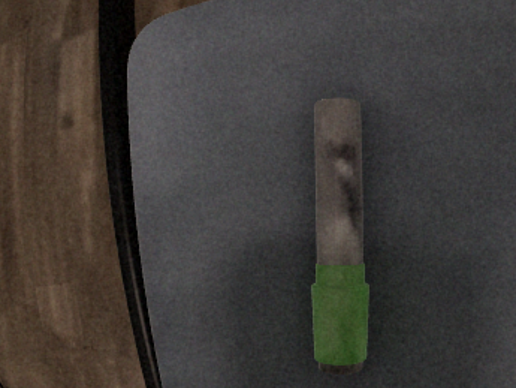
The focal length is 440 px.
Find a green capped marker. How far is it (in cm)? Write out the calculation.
Pixel: (329, 144)
Edge pixels: (337, 97), (340, 265)
Size in pixels = sqrt((340 - 337)^2 + (265 - 97)^2) = 168 px
Actual size ≈ 5.8 cm
Distance from the camera = focal length * actual size / size in pixels = 440 * 5.8 / 168 = 15.2 cm
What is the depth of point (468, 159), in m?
0.153
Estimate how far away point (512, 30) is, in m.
0.147
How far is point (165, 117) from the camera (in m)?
0.173
